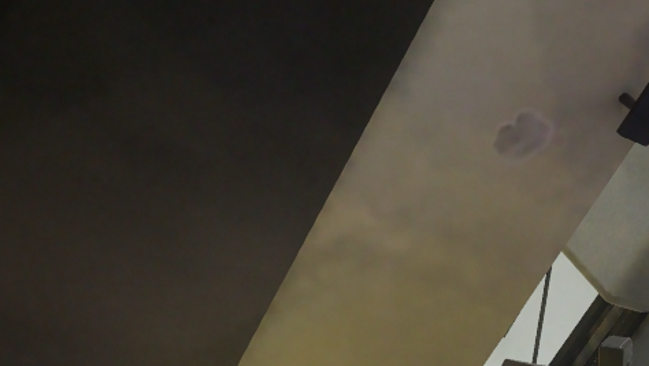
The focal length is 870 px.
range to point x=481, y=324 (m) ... 0.77
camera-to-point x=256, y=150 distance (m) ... 0.59
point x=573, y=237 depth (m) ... 1.23
